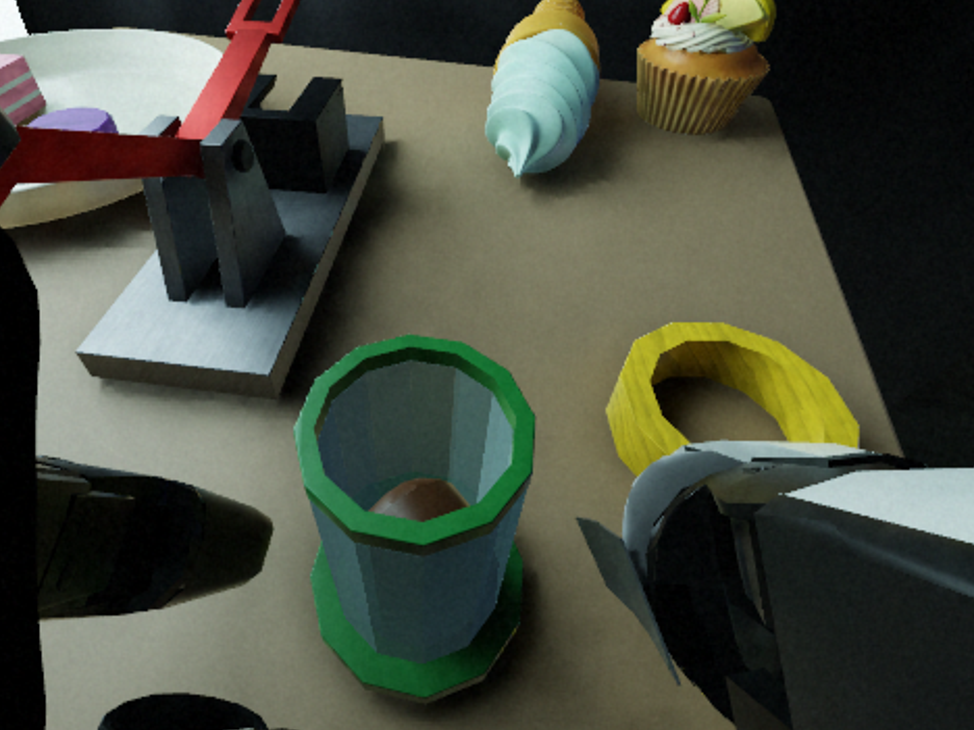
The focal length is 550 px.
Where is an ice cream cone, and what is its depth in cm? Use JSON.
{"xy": [556, 67], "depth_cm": 26.6}
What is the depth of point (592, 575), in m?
0.137
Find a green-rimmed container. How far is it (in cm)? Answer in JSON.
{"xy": [411, 402], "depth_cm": 11.4}
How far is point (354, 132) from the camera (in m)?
0.278
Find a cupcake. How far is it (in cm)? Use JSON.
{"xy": [725, 25], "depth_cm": 27.8}
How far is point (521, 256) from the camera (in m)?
0.228
